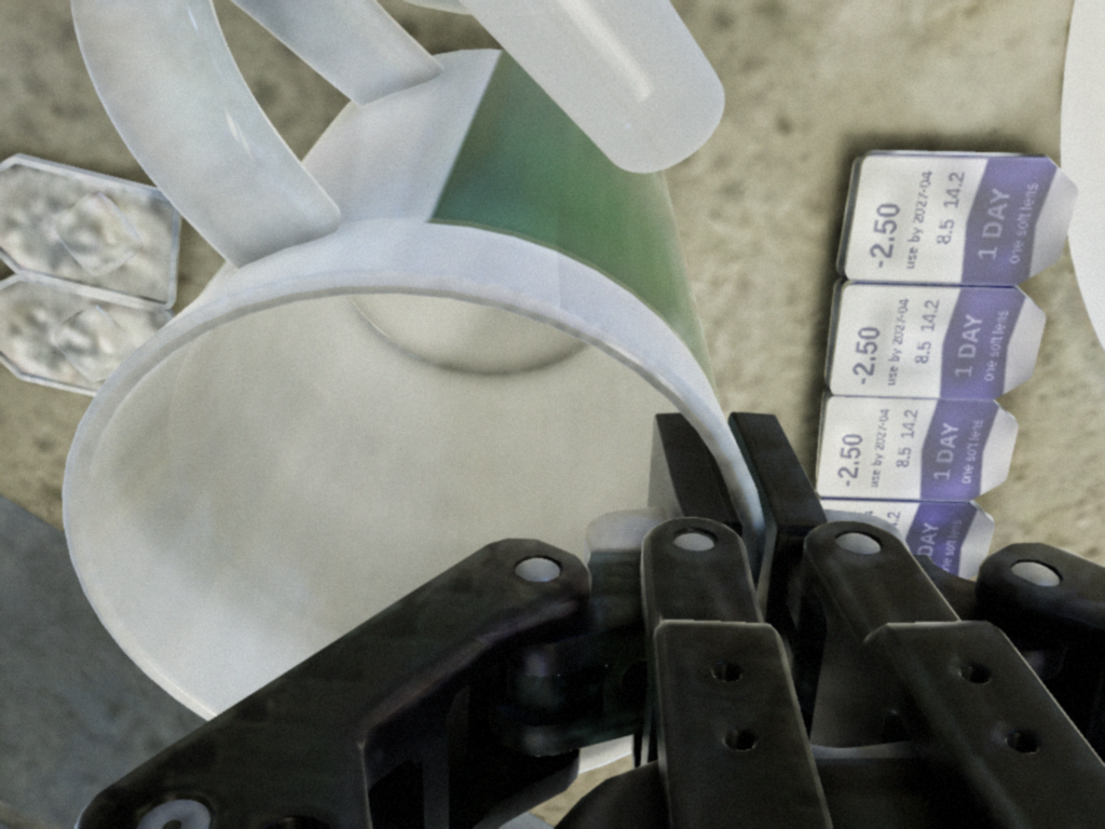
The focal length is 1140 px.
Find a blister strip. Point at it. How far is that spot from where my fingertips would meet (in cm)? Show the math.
Where the fingertips would meet: at (704, 471), depth ≈ 17.5 cm
Blister strip: at (922, 391), depth ≈ 26.2 cm
Ahead = object depth - fingertip depth = 26.2 - 17.5 = 8.7 cm
Right of the fingertips ≈ 6.2 cm
Down from the fingertips ≈ -1.4 cm
Distance = √(ahead² + right² + down²) = √(8.7² + 6.2² + (-1.4)²) = 10.8 cm
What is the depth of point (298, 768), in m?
0.093
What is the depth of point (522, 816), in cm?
38.0
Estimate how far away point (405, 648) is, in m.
0.109
